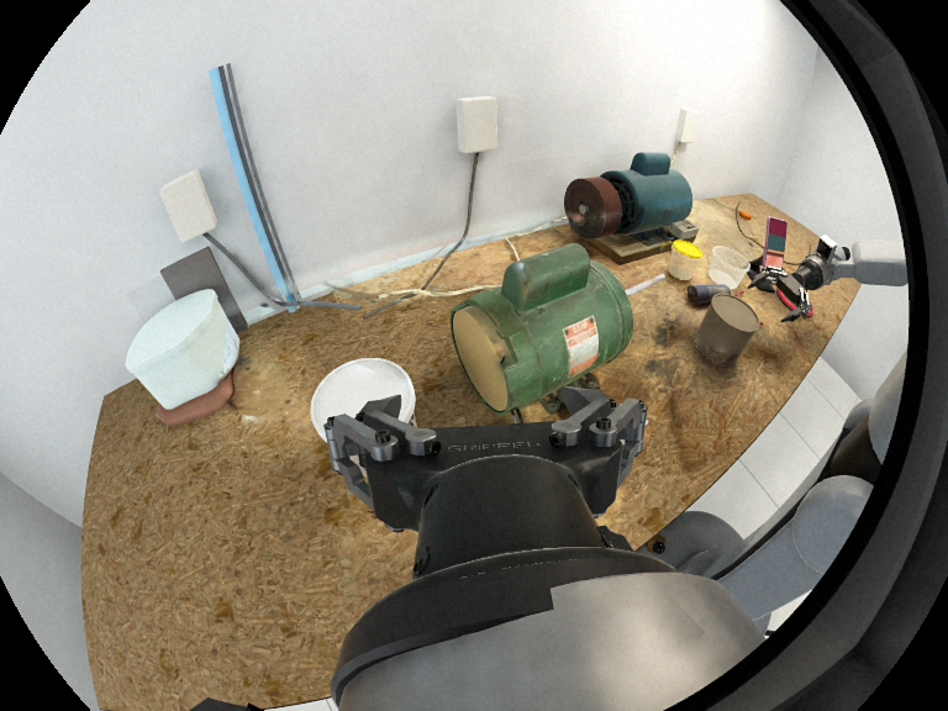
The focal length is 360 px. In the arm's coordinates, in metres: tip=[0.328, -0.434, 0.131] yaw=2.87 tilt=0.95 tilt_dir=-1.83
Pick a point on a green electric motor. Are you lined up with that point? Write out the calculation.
Green electric motor: at (570, 320)
Spot straight below the gripper: (482, 473)
Error right in the image ≈ 0.121 m
Error up in the image ≈ 0.176 m
Image right, in the arm's axes = (cos(yaw), sin(yaw)) = (cos(2.87), sin(2.87)) = (-0.963, 0.268)
Image up, in the arm's axes = (-sin(yaw), cos(yaw)) = (-0.268, -0.963)
Move = error right · image right + error up · image up = 0.121 · (-0.963, 0.268) + 0.176 · (-0.268, -0.963) = (-0.164, -0.137) m
Goal = tip + move = (0.328, -0.434) + (-0.164, -0.137) = (0.164, -0.571) m
Distance to move = √((-0.164)² + (-0.137)²) = 0.214 m
Lined up (within 0.02 m)? 0.214 ≥ 0.02, so no
